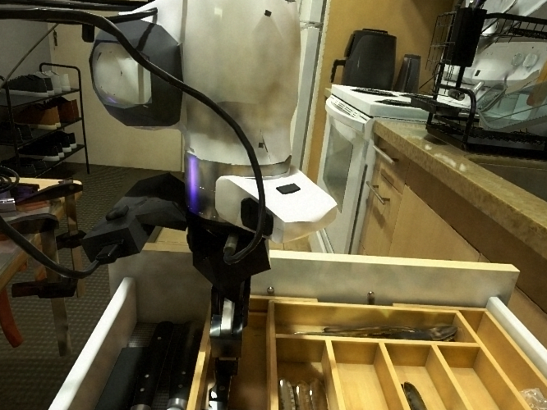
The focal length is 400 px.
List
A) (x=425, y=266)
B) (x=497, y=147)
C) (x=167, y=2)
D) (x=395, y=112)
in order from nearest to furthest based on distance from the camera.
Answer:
(x=167, y=2) → (x=425, y=266) → (x=497, y=147) → (x=395, y=112)

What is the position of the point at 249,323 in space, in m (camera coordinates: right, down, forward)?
(-0.029, 0.148, 0.501)

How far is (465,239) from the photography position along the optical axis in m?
0.79

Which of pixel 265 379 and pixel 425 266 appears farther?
pixel 425 266

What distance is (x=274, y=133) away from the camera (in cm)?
30.6

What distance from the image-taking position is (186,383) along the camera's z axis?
40.5 centimetres

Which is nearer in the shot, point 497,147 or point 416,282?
point 416,282

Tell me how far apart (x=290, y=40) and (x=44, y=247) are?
52.6 cm

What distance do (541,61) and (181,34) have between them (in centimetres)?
147.9

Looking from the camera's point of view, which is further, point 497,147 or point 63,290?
point 497,147

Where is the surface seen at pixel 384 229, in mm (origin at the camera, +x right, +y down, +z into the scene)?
(355, 78, 1256)

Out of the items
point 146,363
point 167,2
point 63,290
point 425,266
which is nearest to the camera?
point 167,2

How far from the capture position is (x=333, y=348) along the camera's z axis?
0.43 metres

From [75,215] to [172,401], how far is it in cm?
52.4

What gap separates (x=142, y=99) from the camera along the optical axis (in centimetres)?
30.5

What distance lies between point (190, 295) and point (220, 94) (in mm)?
287

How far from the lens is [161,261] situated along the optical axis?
18.59 inches

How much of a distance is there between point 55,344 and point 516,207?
149.4 centimetres

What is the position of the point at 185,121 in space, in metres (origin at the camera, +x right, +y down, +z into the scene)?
(-0.066, -0.063, 0.311)

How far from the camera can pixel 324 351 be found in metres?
0.43

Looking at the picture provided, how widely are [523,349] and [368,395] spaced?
19.4cm

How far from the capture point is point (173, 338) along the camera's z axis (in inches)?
18.90

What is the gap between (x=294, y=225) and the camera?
0.918 ft
